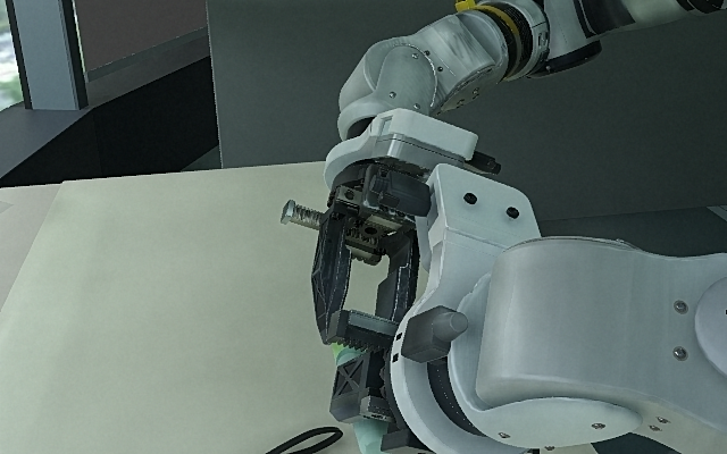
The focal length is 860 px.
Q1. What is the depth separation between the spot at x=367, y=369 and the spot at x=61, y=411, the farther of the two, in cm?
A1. 21.7 centimeters

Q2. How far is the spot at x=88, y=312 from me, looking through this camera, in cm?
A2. 69.0 centimeters

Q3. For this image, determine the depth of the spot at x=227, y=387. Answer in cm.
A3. 58.4 centimeters

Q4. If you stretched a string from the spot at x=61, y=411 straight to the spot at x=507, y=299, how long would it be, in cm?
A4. 40.4 centimeters

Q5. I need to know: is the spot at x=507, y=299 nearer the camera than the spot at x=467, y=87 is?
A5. yes

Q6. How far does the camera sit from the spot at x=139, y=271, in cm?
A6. 75.8 centimeters

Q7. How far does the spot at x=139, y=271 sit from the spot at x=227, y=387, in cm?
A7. 21.6 centimeters

